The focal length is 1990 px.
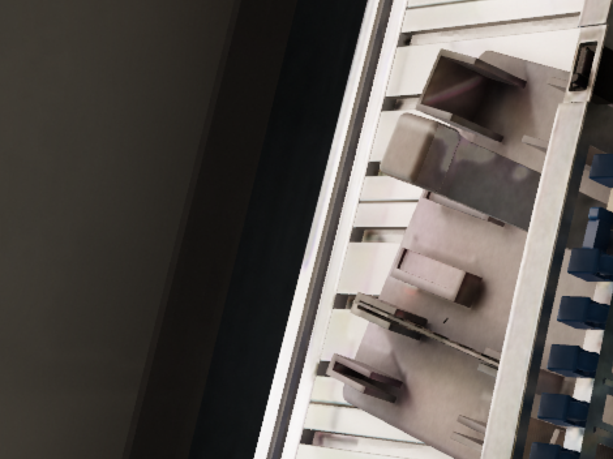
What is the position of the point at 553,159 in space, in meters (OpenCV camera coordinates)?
(0.099, -0.028, 0.797)

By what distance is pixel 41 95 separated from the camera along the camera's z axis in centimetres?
243.7

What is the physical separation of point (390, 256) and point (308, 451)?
0.396ft

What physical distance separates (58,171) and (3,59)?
0.509 ft

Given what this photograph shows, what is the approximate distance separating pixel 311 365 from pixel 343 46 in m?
1.459

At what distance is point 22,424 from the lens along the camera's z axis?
241.3 cm

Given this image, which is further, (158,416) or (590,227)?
(158,416)

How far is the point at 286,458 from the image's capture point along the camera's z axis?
1.145m

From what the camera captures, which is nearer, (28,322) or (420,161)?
(420,161)

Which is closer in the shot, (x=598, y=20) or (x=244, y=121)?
(x=598, y=20)

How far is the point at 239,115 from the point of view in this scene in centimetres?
261.8

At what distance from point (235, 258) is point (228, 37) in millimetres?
292

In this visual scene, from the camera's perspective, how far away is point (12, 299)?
2406 mm

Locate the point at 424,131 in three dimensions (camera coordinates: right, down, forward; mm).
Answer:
(54, -45, 904)

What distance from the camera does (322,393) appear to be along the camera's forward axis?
1.138 meters

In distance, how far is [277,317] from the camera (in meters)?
2.507

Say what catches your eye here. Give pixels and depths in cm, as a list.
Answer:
- ram module (442, 340): 101.8 cm

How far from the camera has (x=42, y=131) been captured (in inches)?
95.97
